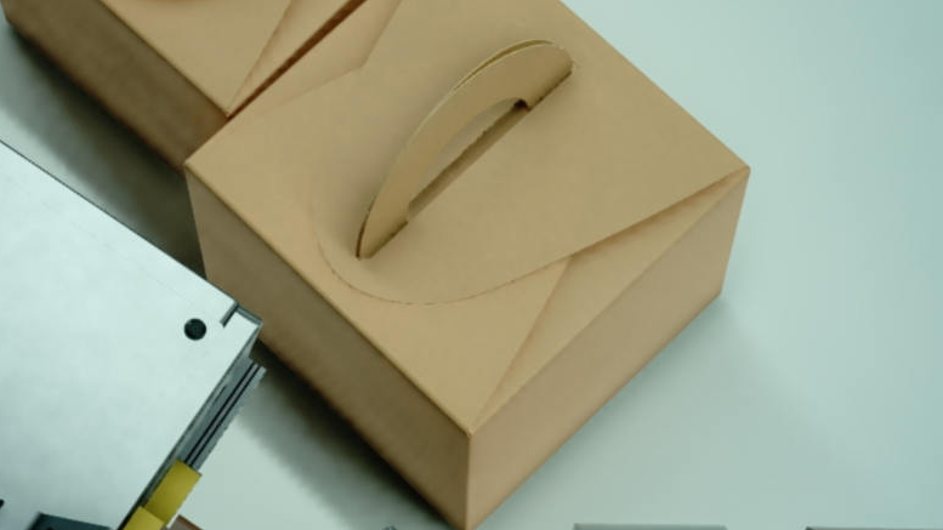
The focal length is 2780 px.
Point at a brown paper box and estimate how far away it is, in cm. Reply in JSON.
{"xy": [368, 232], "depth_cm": 63.3}
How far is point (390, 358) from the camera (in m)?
0.63
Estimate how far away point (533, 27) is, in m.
0.66
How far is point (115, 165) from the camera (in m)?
0.75
